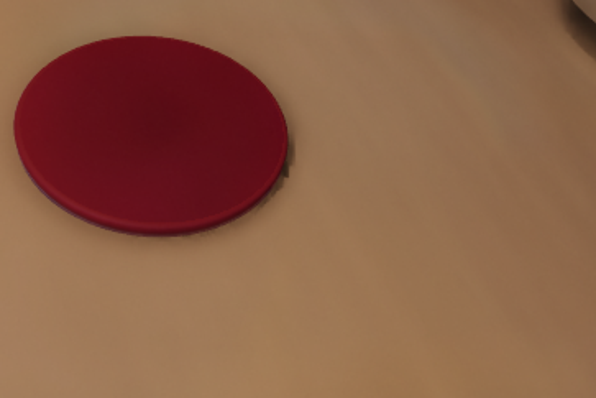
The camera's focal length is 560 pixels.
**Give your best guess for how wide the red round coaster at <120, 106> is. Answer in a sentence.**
The span of the red round coaster at <120, 106> from edge to edge is 8.8 centimeters.

